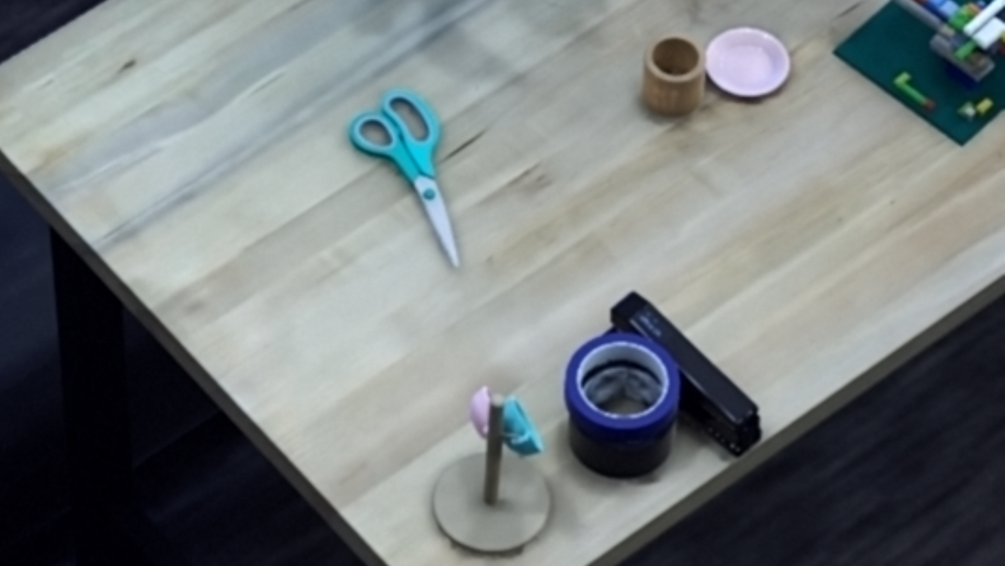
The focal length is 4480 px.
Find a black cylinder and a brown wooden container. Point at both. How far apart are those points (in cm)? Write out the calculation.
Black cylinder: pixel (652, 451), depth ≈ 392.9 cm
Brown wooden container: pixel (669, 58), depth ≈ 419.6 cm
Offset across the image ≈ 35.6 cm
Depth offset = 419.6 − 392.9 = 26.7 cm
Straight-line distance = √(offset across the image² + depth offset²) = √(35.6² + 26.7²) = 44.5 cm
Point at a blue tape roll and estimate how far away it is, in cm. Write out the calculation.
Location: (598, 421)
Edge pixels: (564, 388), (679, 388)
Size in the image = 679 − 564 = 115 px
Real size ≈ 10.1 cm
Depth = focal length × real size / size in the image = 4480 × 10.1 / 115 = 393.5 cm
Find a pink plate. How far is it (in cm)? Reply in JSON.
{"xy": [752, 62], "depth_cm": 422.3}
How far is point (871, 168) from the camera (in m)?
4.159
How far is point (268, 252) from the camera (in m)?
4.090
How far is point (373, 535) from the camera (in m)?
3.917
